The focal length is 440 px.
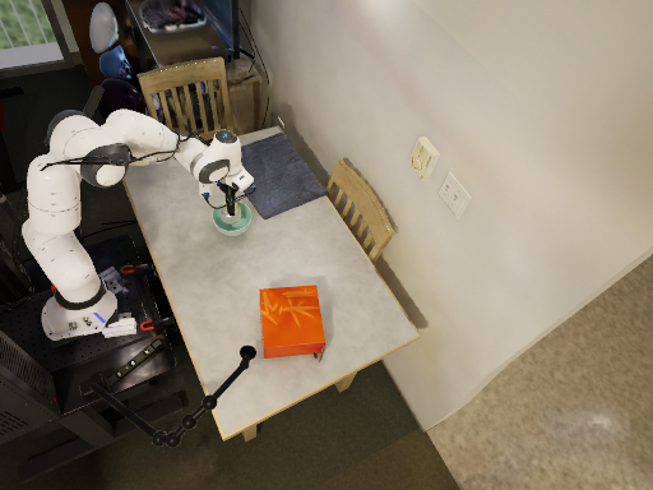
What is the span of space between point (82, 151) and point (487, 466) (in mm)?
2127

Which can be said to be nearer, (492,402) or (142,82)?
(142,82)

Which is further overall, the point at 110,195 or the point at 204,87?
the point at 110,195

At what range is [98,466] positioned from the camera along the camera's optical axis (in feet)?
6.221

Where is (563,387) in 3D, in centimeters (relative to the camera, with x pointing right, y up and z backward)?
(126.9, -76.3, -237.9)

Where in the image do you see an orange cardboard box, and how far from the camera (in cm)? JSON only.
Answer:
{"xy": [299, 309], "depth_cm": 148.9}

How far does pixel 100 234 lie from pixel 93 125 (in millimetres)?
1702

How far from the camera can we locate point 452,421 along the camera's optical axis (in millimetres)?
2199

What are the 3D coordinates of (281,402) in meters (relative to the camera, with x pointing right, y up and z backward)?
(-0.144, -0.500, -1.409)

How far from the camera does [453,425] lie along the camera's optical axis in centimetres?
218.9

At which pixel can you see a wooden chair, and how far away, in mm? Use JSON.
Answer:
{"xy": [189, 70], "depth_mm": 2123}

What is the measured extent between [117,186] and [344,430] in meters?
1.972

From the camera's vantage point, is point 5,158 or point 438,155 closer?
point 438,155

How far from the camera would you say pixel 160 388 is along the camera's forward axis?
210.9 cm

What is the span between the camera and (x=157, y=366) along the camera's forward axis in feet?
4.747

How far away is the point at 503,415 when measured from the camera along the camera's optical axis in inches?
88.58

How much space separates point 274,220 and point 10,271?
0.907 meters

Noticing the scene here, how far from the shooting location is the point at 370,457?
6.741ft

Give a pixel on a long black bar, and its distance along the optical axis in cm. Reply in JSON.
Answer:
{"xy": [154, 348], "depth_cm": 146.2}

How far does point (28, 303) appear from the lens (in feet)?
4.877
